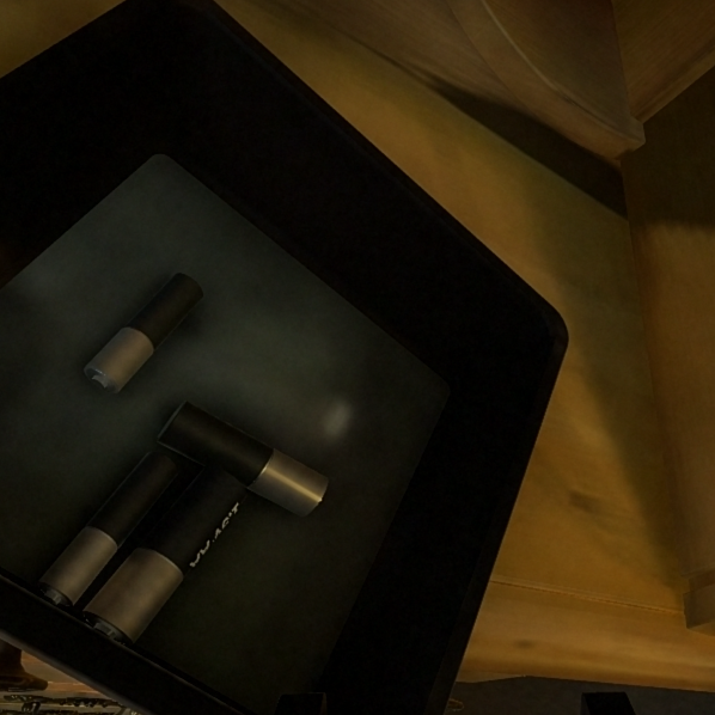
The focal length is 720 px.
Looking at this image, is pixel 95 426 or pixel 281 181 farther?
pixel 281 181

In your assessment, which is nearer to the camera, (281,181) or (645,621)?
(281,181)

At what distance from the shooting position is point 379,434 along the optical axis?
0.250m

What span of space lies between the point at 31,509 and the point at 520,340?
16.3 cm

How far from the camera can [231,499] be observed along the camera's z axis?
200 millimetres

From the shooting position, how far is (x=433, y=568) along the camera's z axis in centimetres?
20.4

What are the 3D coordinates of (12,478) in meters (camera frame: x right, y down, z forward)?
(-0.086, 0.031, 0.188)

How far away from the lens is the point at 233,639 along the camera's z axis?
0.197 m

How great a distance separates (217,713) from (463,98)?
311 mm

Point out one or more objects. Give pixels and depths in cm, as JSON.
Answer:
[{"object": "small battery", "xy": [164, 319], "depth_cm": 21.7}]

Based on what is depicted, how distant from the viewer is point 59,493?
192 mm

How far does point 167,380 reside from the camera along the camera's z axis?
0.720 feet

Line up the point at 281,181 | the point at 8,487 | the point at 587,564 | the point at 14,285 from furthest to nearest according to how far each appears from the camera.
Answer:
the point at 587,564 → the point at 281,181 → the point at 14,285 → the point at 8,487

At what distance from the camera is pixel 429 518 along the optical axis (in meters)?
0.226

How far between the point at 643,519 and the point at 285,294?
18.6 centimetres

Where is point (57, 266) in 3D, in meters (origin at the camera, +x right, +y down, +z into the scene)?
(-0.085, -0.026, 0.218)

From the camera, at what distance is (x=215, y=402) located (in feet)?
0.736

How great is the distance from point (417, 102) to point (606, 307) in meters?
0.137
